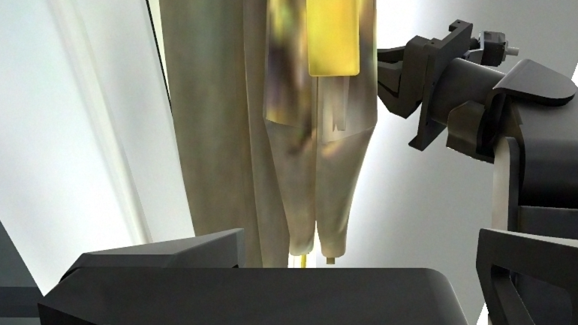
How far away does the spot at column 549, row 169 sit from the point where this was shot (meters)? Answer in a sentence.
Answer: The distance between the lens and the spot at column 549, row 169 is 0.363m.
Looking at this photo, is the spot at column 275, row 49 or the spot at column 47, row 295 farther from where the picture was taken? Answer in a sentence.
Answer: Of the spot at column 275, row 49 and the spot at column 47, row 295, the more remote from the camera is the spot at column 275, row 49.
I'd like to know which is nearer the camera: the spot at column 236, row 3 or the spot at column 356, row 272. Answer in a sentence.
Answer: Between the spot at column 236, row 3 and the spot at column 356, row 272, the one closer to the camera is the spot at column 356, row 272.
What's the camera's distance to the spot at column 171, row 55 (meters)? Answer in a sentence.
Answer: Seen from the camera, the spot at column 171, row 55 lies at a depth of 0.359m.
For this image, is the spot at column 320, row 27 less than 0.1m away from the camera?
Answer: Nope
